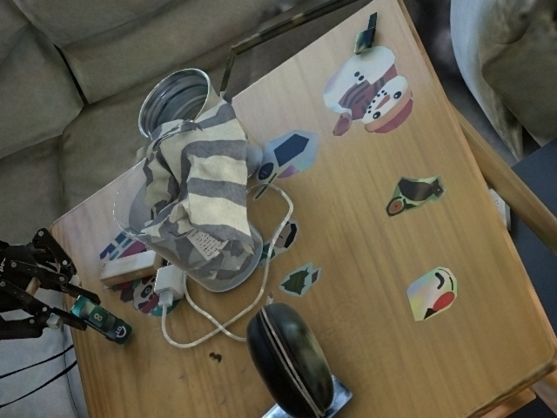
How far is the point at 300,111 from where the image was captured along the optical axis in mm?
2423

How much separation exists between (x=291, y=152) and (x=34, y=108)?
1.397 metres

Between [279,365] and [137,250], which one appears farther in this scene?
[137,250]

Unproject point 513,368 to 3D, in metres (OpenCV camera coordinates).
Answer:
(0.221, 0.150, 2.031)

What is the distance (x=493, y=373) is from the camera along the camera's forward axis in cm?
204.3

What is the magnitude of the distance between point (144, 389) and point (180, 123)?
0.287 m

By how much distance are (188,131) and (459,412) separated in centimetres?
44.1

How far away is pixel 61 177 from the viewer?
3.701 meters

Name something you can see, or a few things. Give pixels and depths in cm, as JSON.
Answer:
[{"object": "striped cloth", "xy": [179, 192], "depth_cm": 228.9}, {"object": "black case", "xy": [278, 353], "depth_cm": 210.5}, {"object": "bent dark strip", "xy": [364, 42], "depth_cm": 241.7}, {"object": "rectangular wooden block", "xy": [148, 267], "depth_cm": 239.7}, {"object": "white cable", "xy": [232, 336], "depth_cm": 226.7}, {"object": "white charger", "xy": [169, 292], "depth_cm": 234.7}]

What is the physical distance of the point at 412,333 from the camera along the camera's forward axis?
83.95 inches

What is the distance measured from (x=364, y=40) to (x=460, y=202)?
300mm

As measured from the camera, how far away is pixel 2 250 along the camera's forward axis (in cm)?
239.3

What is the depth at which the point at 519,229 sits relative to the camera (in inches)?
114.14

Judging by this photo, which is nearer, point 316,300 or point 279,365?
point 279,365

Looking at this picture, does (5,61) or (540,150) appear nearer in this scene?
(540,150)

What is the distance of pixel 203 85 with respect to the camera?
7.810 ft

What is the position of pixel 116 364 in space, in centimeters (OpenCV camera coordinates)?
(-17.7, 16.9, 236.0)

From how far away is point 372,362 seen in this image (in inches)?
84.28
